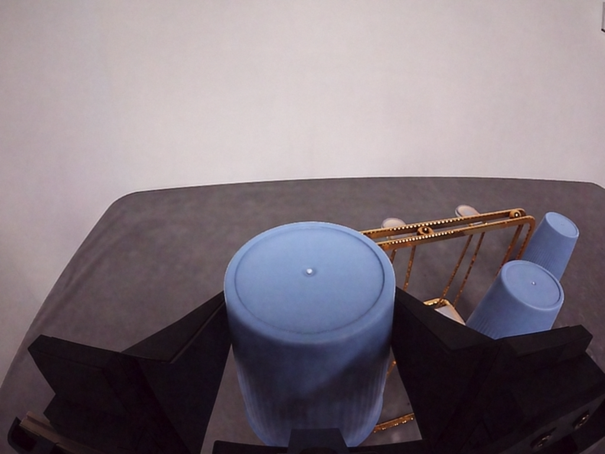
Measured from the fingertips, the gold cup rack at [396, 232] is 0.081 m away.
